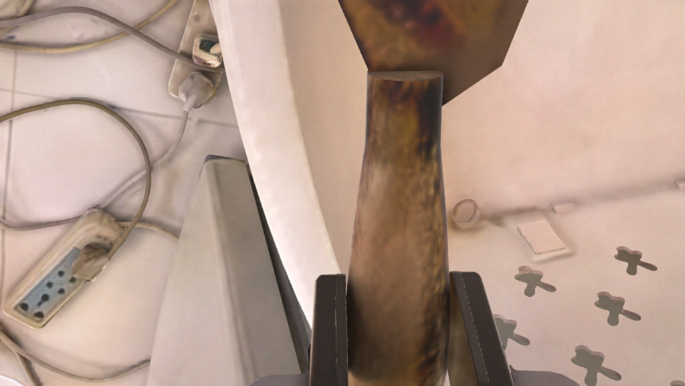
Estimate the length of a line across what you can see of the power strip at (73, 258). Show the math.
Actual size ≈ 17.4 cm
Edge pixels: (17, 320), (113, 217)
Apparent size = √((113 - 17)² + (320 - 217)²) = 141 px
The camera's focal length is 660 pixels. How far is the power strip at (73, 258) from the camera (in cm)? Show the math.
Depth = focal length · actual size / apparent size = 660 · 17.4 / 141 = 81.4 cm
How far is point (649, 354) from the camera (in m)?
0.25
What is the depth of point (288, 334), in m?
0.48
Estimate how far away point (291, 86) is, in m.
0.18
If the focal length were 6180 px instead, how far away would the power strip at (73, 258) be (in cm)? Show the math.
Depth = focal length · actual size / apparent size = 6180 · 17.4 / 141 = 762.6 cm
